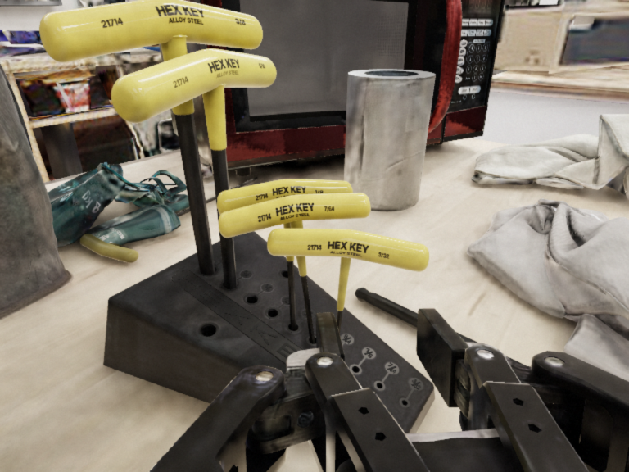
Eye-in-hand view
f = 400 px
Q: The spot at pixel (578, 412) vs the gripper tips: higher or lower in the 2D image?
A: lower
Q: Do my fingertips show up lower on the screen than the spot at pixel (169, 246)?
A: yes
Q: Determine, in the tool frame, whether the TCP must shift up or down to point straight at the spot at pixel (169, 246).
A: down
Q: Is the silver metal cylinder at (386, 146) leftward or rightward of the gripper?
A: right
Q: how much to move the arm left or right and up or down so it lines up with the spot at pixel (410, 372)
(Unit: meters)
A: right: 0.037, down: 0.058
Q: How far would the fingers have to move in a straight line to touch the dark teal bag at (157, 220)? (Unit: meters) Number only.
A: 0.330
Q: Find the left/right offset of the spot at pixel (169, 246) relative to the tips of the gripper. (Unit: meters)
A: left: 0.161
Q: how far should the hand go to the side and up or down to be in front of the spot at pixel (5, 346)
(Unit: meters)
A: left: 0.240, down: 0.064
